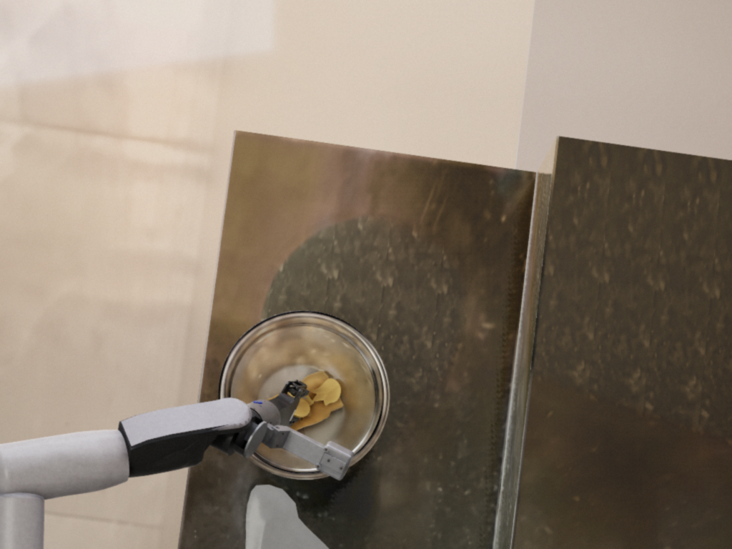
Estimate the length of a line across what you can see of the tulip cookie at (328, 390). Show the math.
True size ≈ 4.4 cm
Opposite edges: (316, 400), (339, 384)
Size in pixels = sqrt((339 - 316)^2 + (400 - 384)^2) = 28 px
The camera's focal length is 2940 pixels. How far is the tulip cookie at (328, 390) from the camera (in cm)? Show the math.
Distance from the camera = focal length * true size / size in pixels = 2940 * 4.4 / 28 = 462.0 cm
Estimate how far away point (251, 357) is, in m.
4.49
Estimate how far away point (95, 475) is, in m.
4.12
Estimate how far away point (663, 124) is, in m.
5.60
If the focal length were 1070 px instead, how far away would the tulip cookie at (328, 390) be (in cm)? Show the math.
Distance from the camera = focal length * true size / size in pixels = 1070 * 4.4 / 28 = 168.1 cm
